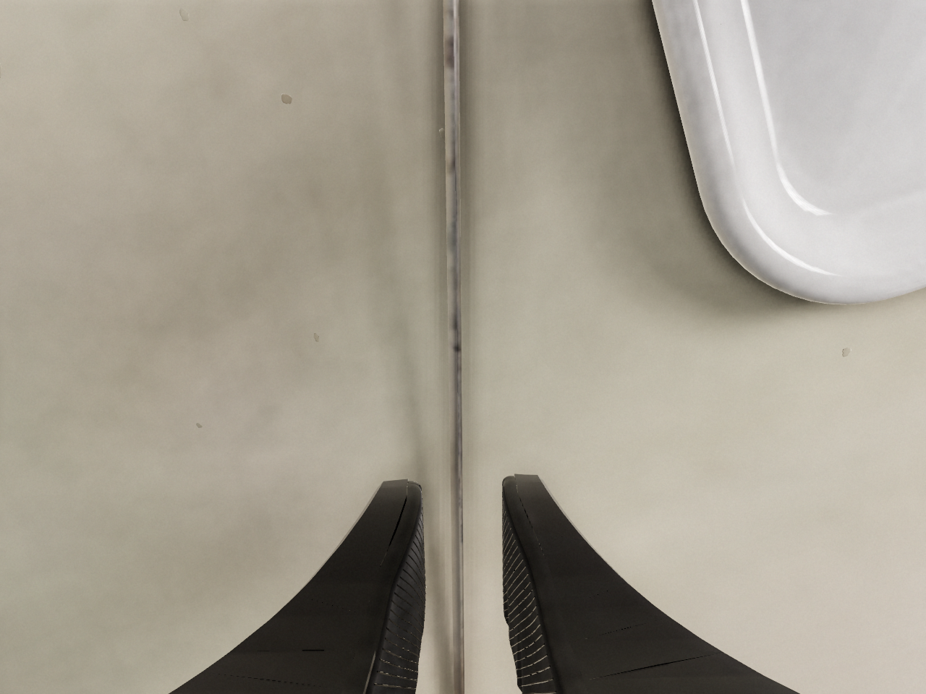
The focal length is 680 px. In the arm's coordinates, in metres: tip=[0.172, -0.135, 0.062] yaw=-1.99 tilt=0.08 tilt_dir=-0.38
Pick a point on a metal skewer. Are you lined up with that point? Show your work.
Metal skewer: pixel (455, 298)
Spot straight below the gripper: (462, 457)
Error right in the image ≈ -0.001 m
Error up in the image ≈ 0.036 m
Image right, in the arm's axes = (cos(yaw), sin(yaw)) = (cos(-1.99), sin(-1.99)) = (-0.407, -0.913)
Image up, in the arm's axes = (-sin(yaw), cos(yaw)) = (0.913, -0.407)
Move = error right * image right + error up * image up = -0.001 * (-0.407, -0.913) + 0.036 * (0.913, -0.407) = (0.033, -0.014) m
New position = tip + move = (0.172, -0.135) + (0.033, -0.014) = (0.205, -0.149) m
Length of the move = sqrt(0.033^2 + (-0.014)^2) = 0.036 m
Lined up (within 0.02 m)? 0.036 >= 0.02, so no
